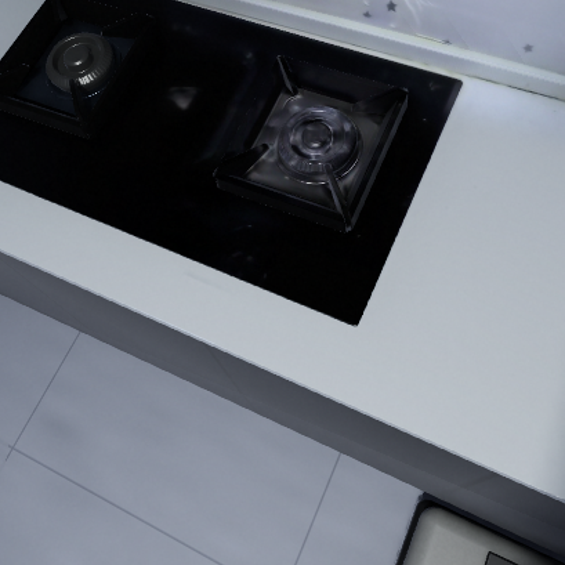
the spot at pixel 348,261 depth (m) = 0.803
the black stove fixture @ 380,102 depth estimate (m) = 0.839
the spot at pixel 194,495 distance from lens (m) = 1.477
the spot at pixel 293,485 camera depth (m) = 1.457
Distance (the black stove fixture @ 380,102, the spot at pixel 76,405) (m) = 1.190
